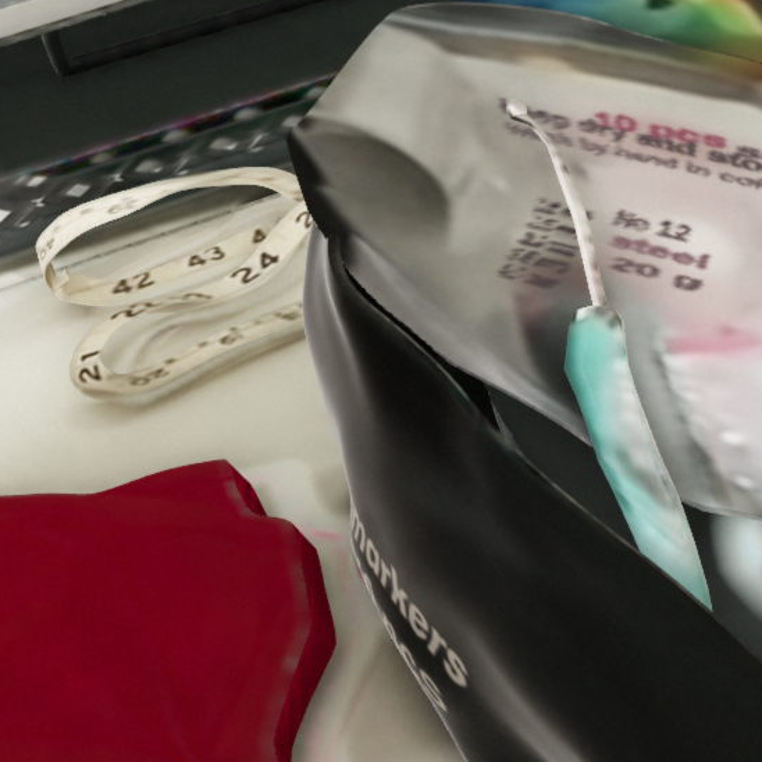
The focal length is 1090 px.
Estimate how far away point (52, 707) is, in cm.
23.3
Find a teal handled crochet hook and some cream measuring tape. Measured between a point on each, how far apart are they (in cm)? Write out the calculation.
Teal handled crochet hook: pixel (659, 523), depth ≈ 17.4 cm
Cream measuring tape: pixel (291, 228), depth ≈ 36.1 cm
Difference in the image plane ≈ 8.9 cm
Depth difference = 36.1 − 17.4 = 18.7 cm
Total distance = √(difference in the image plane² + depth difference²) = √(8.9² + 18.7²) = 20.7 cm
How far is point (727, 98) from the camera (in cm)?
18.9
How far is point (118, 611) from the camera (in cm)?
24.6
